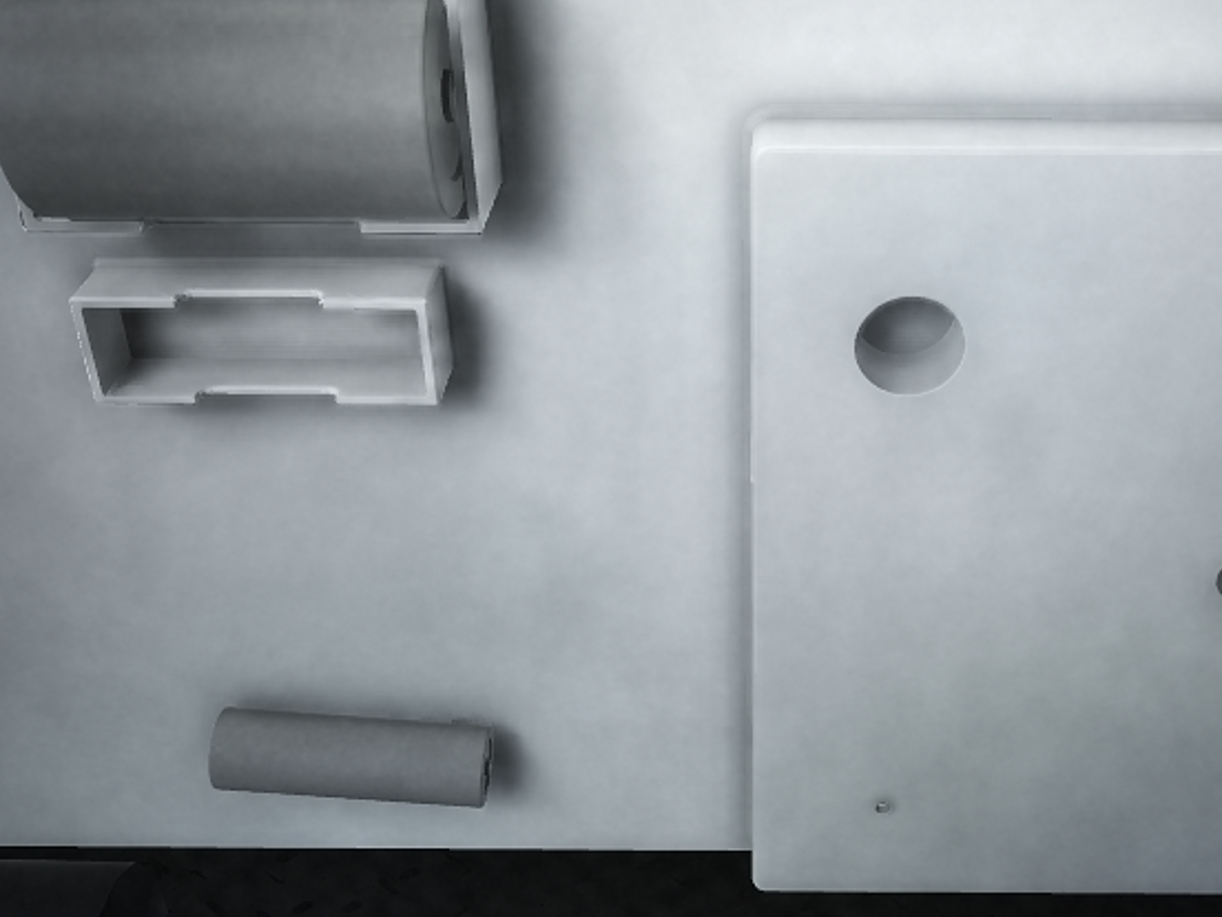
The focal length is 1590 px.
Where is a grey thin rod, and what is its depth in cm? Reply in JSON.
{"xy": [359, 754], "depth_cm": 29.0}
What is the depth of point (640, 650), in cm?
29.3
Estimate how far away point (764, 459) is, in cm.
25.5
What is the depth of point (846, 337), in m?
0.243
